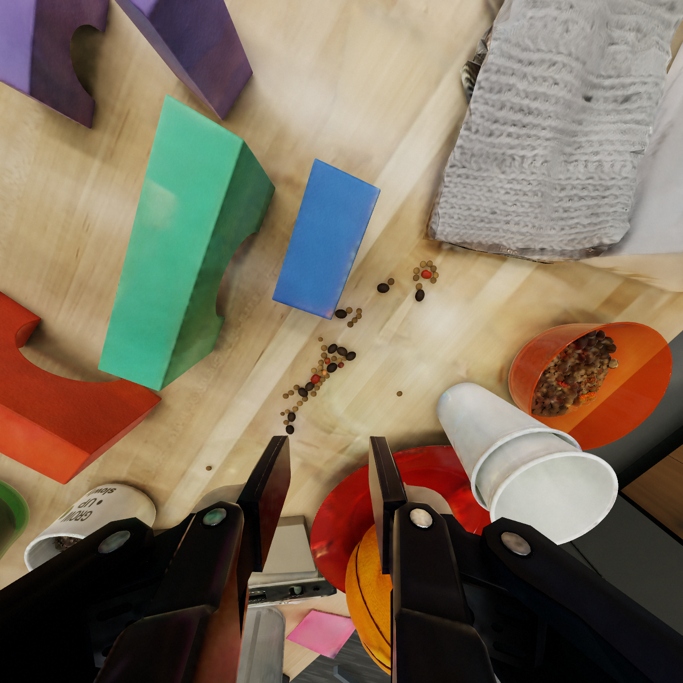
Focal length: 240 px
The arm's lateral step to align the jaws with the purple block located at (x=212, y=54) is 0.066 meters left.
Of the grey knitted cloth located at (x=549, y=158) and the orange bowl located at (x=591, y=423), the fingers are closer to the grey knitted cloth.
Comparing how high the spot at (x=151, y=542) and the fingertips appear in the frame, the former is lower.
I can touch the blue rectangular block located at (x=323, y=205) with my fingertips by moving 0.004 meters left, 0.116 meters up and 0.036 meters forward.
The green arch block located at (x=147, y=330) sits 0.126 meters from the gripper's fingertips.
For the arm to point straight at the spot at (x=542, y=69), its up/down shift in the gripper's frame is 0.205 meters up.
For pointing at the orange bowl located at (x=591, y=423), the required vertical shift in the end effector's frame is down.
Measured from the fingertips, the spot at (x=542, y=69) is 0.249 meters away.
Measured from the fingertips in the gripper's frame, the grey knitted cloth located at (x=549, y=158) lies 0.150 meters right, 0.167 meters up and 0.085 meters forward.
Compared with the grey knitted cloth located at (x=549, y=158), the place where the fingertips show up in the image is lower.
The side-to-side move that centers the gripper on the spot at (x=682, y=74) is 0.243 meters right.
